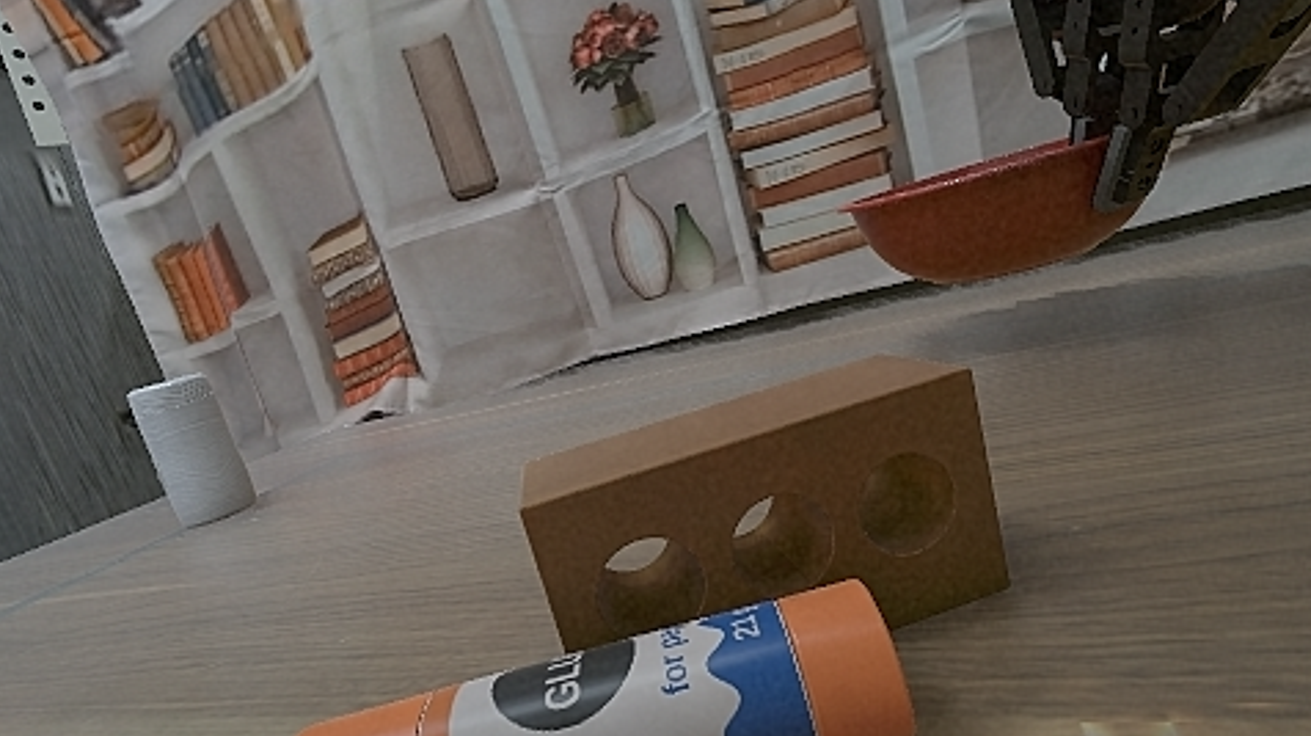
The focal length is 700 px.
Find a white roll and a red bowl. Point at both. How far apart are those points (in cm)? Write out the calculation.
White roll: pixel (199, 439), depth ≈ 47.8 cm
Red bowl: pixel (998, 232), depth ≈ 32.0 cm
Difference in the image plane ≈ 48.3 cm
Depth difference = 47.8 - 32.0 = 15.8 cm
Distance = √(difference in the image plane² + depth difference²) = √(48.3² + 15.8²) = 50.8 cm
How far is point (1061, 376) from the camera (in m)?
0.298
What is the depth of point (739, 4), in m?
0.624
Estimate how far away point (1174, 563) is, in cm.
15.0
